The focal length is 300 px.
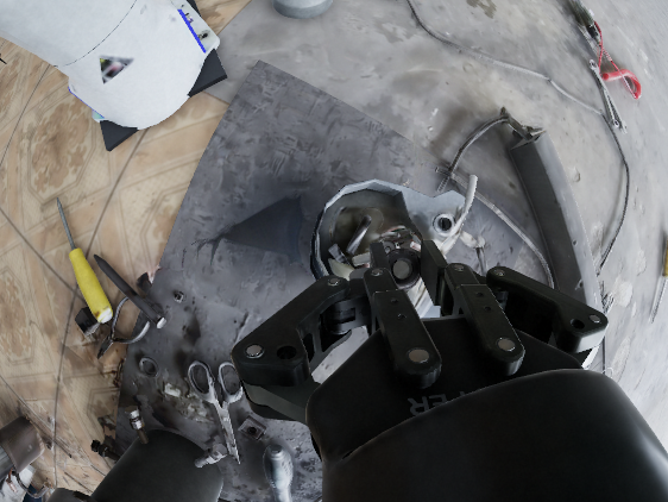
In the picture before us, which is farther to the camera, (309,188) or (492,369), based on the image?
(309,188)

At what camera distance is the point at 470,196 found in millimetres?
247

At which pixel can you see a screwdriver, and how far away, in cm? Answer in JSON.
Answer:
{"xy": [272, 459], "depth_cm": 27.8}

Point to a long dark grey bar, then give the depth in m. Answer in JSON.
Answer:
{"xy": [535, 167], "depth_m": 0.290}

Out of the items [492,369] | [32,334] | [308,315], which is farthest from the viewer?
[32,334]

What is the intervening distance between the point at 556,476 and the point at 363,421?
4.6 centimetres

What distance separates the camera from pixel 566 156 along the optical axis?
1.088 feet

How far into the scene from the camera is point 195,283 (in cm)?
29.7

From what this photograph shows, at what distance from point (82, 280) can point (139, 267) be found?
78mm

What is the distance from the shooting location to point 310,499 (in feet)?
1.038

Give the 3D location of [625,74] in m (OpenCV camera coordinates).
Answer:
(0.570, -0.363, 0.323)

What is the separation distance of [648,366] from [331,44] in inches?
34.86

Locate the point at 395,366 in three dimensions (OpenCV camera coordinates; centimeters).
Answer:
(1.5, 2.9, 7.2)

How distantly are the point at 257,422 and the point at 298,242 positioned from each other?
0.696 feet

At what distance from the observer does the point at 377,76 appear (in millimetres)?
307

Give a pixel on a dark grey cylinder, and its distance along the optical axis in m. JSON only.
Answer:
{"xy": [155, 493], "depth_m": 0.197}

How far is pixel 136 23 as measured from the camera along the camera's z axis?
16.5 cm

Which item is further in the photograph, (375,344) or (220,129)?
(220,129)

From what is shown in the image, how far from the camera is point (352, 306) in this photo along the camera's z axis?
12.1 centimetres

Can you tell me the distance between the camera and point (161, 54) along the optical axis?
21.7 cm

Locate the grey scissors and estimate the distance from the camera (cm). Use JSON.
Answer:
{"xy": [222, 414], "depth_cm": 29.9}
